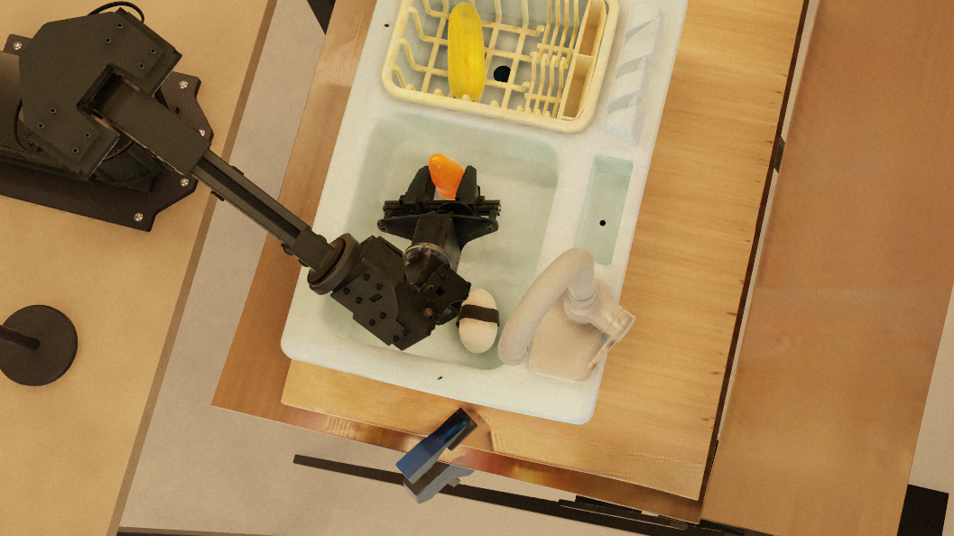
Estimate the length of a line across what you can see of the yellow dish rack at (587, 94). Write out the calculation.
Real size ≈ 18.5 cm
Opposite edges: (395, 22), (607, 64)
Apparent size = √((607 − 395)² + (64 − 22)²) = 216 px
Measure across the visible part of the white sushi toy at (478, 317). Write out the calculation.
Real size ≈ 5.2 cm
Opposite edges: (468, 350), (487, 292)
Apparent size = √((487 − 468)² + (350 − 292)²) = 61 px
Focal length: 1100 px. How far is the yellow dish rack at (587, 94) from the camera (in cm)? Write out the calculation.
Distance = focal length × real size ÷ apparent size = 1100 × 18.5 ÷ 216 = 94.2 cm
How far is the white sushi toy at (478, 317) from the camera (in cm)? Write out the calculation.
Distance = focal length × real size ÷ apparent size = 1100 × 5.2 ÷ 61 = 93.8 cm
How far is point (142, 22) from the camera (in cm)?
69.2
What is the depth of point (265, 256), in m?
1.011
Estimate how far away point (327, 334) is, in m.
0.896
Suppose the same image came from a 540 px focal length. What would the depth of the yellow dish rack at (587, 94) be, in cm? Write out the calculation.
Distance = focal length × real size ÷ apparent size = 540 × 18.5 ÷ 216 = 46.2 cm
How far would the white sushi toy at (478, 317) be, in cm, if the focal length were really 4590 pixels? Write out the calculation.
Distance = focal length × real size ÷ apparent size = 4590 × 5.2 ÷ 61 = 391.3 cm
